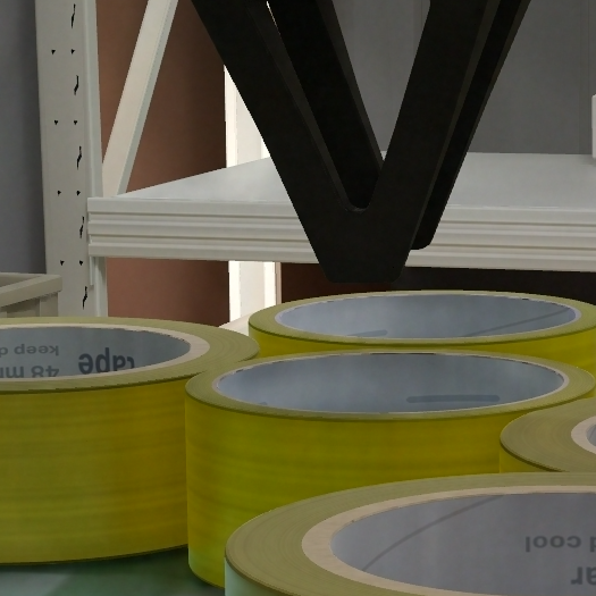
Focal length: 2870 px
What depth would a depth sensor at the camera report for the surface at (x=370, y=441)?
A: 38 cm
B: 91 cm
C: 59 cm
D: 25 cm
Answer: C
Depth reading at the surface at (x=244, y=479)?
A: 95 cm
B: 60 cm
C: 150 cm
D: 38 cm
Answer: B
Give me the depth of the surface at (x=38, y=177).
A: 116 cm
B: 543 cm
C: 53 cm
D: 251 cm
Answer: D
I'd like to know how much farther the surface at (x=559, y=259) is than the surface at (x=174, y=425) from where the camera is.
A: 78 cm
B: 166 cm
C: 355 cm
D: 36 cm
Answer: B
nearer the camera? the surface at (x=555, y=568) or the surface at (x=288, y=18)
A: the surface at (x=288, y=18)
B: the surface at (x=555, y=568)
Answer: B
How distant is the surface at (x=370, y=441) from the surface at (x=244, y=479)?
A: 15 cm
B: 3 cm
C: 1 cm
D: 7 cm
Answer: B
